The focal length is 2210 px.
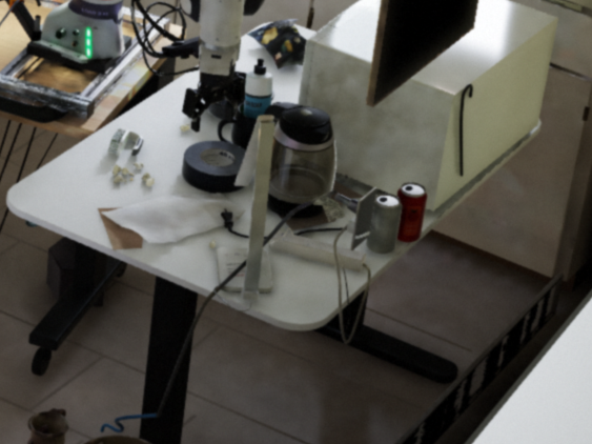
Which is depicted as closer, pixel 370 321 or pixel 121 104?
pixel 121 104

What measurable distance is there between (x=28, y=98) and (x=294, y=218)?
0.740 meters

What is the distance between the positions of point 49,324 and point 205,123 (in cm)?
70.1

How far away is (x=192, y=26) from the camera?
6.367 m

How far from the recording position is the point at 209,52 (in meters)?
4.618

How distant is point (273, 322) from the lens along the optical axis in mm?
4518

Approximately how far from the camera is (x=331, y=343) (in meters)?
5.794

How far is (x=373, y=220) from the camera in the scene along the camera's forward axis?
473.7cm

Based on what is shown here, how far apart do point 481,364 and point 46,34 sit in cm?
138.9

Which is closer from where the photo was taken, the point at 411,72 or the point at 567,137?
the point at 411,72

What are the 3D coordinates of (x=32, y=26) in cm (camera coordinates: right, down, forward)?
(-55.8, -41.2, 466.8)

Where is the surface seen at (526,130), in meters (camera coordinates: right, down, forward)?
(0.548, -0.217, 5.263)

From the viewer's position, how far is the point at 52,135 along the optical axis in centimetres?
655.8

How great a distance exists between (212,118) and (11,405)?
879 mm

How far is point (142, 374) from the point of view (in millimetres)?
5581

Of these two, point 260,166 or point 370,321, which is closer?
point 260,166

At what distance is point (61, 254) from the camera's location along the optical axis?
5.804 metres
